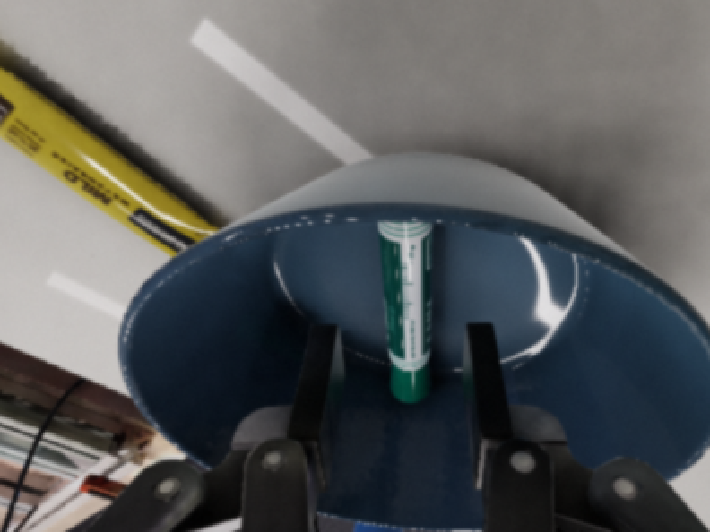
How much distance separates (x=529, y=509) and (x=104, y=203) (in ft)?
0.56

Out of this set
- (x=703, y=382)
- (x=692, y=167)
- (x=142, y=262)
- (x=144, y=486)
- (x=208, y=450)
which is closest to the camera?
(x=144, y=486)

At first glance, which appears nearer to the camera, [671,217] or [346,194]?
[346,194]

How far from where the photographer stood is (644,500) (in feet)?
0.29

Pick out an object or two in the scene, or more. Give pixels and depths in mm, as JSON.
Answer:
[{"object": "yellow packet", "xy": [178, 228], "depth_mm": 197}, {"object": "green white marker", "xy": [407, 344], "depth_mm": 199}]

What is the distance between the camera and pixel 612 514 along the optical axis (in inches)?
3.48

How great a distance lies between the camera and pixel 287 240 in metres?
0.20

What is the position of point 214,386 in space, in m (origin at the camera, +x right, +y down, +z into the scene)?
(-0.051, 0.044, 0.198)

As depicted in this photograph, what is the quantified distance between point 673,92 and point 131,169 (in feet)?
0.55

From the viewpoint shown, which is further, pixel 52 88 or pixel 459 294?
pixel 459 294

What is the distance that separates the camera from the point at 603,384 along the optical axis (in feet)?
0.62

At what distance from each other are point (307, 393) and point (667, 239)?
0.455 ft

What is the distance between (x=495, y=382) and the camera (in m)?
0.12

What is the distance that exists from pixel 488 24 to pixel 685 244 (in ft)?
0.35

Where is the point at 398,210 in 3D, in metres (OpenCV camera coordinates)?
(0.009, -0.010, 0.099)

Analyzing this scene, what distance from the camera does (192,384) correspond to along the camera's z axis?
7.44 inches

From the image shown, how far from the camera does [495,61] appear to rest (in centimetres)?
14.3

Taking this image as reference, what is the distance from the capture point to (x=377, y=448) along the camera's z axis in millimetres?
234
